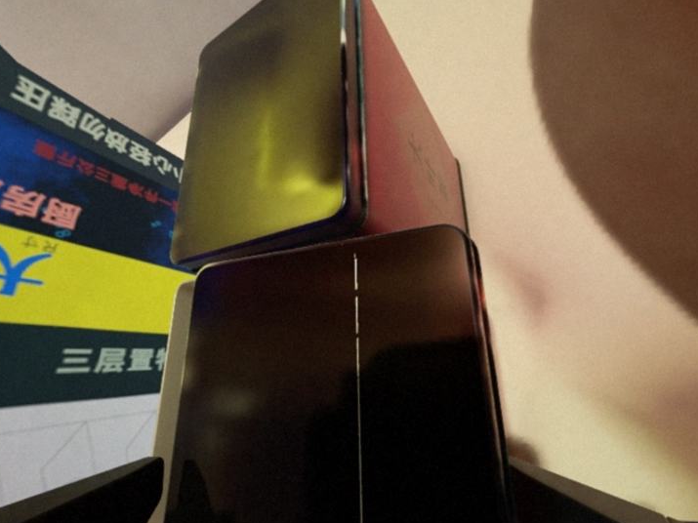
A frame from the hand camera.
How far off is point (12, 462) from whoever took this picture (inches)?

approx. 6.8 in

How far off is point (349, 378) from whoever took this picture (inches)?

approx. 3.1 in

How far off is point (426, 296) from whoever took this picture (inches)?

approx. 3.0 in

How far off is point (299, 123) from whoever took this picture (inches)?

approx. 4.4 in

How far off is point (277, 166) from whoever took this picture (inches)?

approx. 4.5 in

